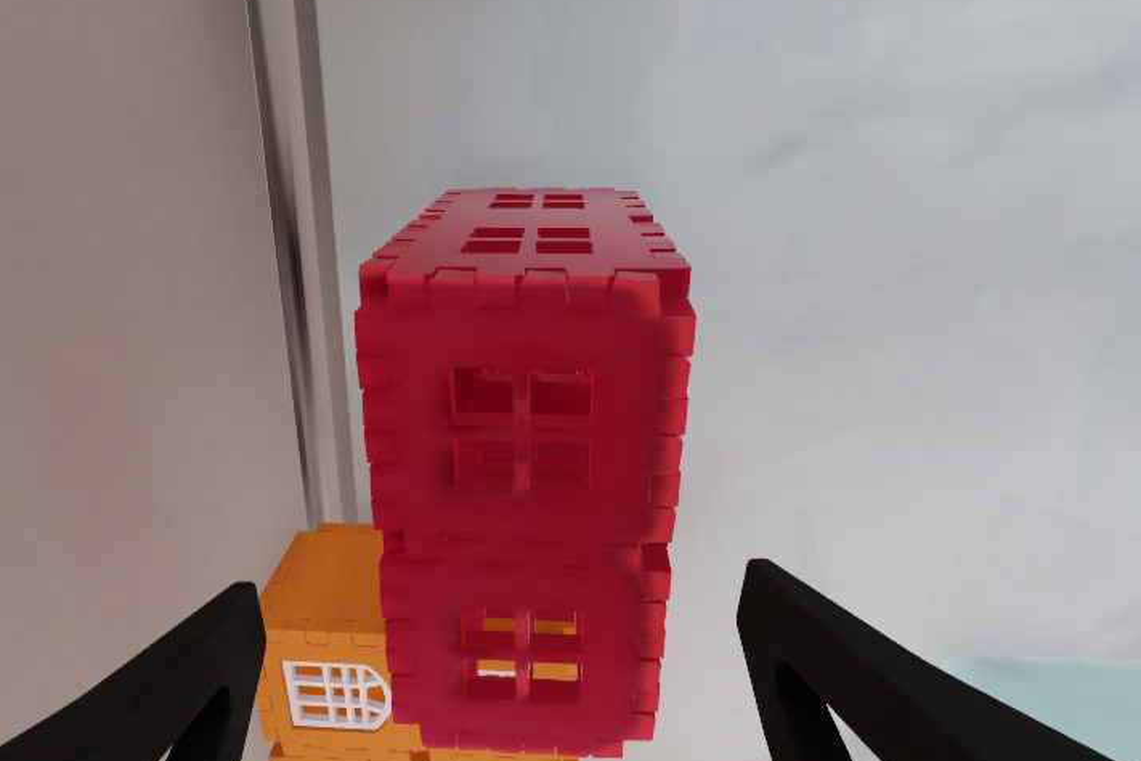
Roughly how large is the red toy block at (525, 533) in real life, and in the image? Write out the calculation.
Actual size ≈ 12.7 cm
Edge pixels: (525, 189), (525, 752)
Size in pixels = 752 - 189 = 563 px
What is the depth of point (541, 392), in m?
0.16
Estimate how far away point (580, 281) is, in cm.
10.0
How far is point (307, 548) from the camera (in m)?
0.23
